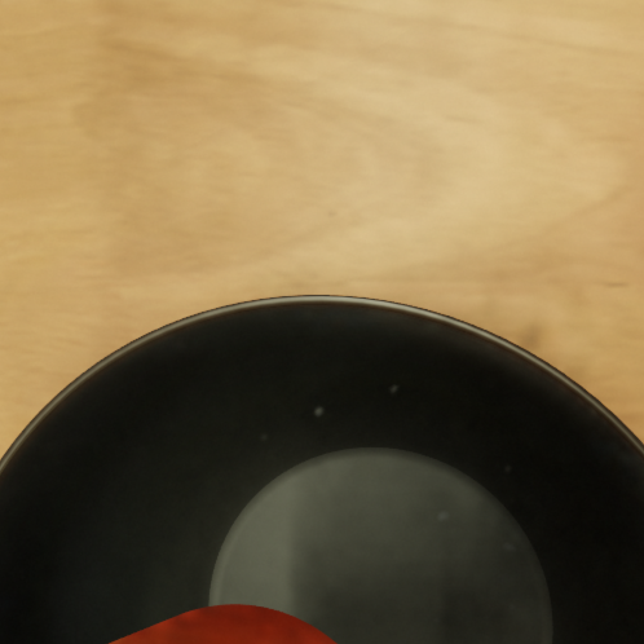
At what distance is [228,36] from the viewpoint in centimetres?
26.4

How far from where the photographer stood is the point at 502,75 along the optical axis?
0.807 ft

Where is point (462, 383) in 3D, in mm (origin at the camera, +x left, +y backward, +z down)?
(-34, -224, 15)

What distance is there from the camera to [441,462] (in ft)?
0.801

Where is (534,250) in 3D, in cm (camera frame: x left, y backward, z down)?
(-5.6, -24.4, -1.9)

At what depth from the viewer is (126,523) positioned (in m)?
0.248

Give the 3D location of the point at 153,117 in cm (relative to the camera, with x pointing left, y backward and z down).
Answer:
(4.6, -27.0, -5.6)

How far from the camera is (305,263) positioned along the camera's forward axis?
260 mm

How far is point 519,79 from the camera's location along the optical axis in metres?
0.245

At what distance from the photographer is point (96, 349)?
275mm

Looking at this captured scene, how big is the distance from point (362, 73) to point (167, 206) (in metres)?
0.065

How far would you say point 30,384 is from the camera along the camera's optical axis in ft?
0.920

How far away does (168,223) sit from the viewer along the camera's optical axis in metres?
0.269
